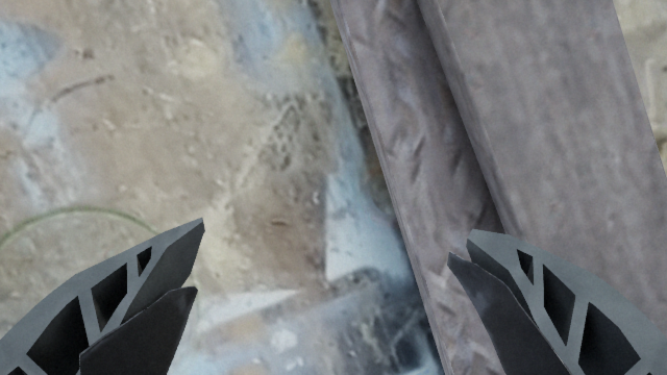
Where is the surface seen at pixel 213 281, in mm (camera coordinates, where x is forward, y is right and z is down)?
(240, -66, 52)

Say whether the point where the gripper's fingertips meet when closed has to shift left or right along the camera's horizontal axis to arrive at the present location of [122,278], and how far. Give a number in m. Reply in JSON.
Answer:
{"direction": "left", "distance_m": 0.052}

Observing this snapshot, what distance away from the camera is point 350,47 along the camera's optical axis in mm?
194

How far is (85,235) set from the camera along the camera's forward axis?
229 mm

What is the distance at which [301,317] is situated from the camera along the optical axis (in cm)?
24.8

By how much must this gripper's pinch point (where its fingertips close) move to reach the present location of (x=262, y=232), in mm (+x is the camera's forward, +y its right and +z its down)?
(105, -38, 7)

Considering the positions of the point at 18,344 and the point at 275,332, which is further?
the point at 275,332

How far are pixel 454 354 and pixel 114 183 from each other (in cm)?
19.5

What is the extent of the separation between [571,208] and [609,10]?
0.085 meters

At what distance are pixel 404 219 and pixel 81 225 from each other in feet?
0.547

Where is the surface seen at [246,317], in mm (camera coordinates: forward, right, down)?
(244, -49, 73)

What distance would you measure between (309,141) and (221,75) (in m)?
0.056

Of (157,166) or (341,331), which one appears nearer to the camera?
(157,166)

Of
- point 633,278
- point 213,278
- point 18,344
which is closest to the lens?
point 18,344

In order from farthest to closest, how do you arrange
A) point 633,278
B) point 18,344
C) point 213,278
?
point 213,278, point 633,278, point 18,344

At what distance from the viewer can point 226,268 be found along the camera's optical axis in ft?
0.785

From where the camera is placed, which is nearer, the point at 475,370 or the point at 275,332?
the point at 475,370

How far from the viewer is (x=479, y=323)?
0.712 feet

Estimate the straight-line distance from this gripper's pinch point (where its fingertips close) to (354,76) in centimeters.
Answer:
10.3

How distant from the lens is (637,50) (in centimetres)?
24.6

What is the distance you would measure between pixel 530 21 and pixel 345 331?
18.4 centimetres

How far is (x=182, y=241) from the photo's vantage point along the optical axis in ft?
0.401

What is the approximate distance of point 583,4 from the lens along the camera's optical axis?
0.595 feet

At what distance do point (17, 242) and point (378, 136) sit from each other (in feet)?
0.634

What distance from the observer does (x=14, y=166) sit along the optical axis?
22.1 cm

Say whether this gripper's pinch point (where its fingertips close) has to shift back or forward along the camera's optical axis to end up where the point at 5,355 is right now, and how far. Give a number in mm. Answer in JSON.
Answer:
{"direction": "back", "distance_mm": 50}

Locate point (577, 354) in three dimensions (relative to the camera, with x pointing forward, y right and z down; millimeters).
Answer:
(83, 46, 32)
